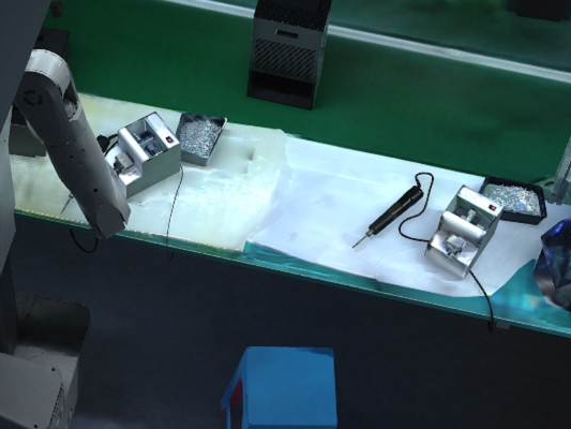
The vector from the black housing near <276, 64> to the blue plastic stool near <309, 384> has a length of 0.90 m.
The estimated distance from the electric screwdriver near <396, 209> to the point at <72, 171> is 1.06 m.
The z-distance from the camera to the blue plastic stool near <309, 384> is 4.14 m.
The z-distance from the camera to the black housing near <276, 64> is 4.22 m.
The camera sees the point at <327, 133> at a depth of 4.31 m.
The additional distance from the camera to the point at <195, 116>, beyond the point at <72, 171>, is 0.80 m.
